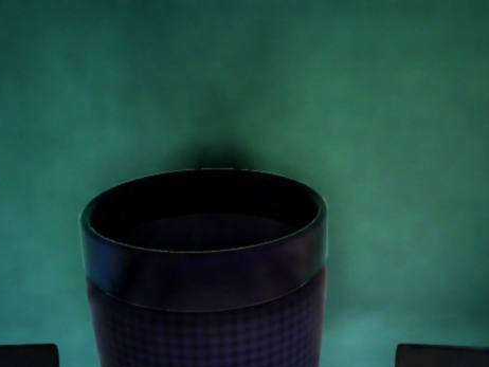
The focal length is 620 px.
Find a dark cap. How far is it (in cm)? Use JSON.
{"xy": [242, 294], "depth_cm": 7.7}
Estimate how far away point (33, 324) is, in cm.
12.0
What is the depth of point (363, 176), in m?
0.109
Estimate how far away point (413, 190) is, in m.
0.110
